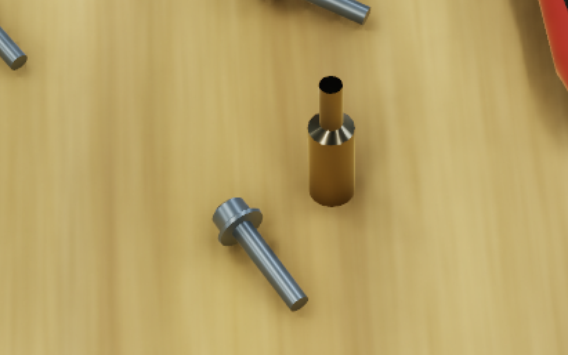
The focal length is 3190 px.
what is distance of the spot at column 556, row 140 to the camera
Use centimeters.
82.9
Distance of the spot at column 401, row 100 from the lens? Use centimeters.
83.9
What distance is the small brown socket at column 324, row 188 from the camera at? Use centimeters.
81.0
Is the gap between the camera and the spot at column 326, row 315 smaller than 180 cm? (yes/no)
Yes
distance camera the spot at column 155, row 96
Use centimeters.
84.1
